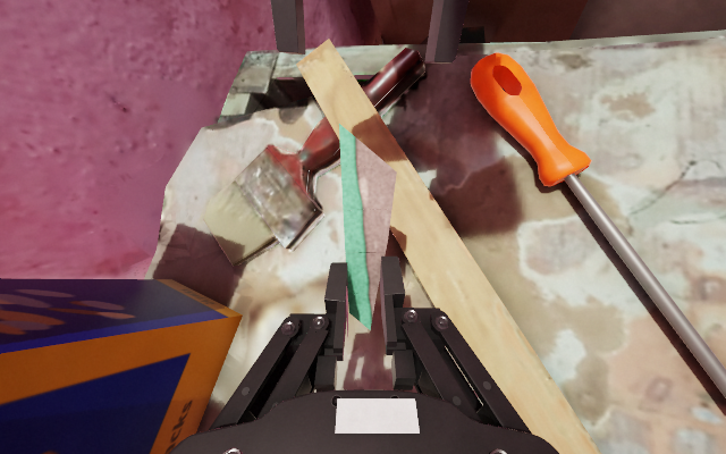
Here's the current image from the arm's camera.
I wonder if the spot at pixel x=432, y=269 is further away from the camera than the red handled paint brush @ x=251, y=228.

No

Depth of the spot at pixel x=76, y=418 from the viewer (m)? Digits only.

0.141

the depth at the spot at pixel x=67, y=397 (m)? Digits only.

0.135

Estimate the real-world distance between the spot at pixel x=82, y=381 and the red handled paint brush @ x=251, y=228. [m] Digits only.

0.135

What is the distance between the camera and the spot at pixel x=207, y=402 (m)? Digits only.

0.227

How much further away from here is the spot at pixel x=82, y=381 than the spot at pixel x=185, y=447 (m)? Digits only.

0.078

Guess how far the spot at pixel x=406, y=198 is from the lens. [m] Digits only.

0.189

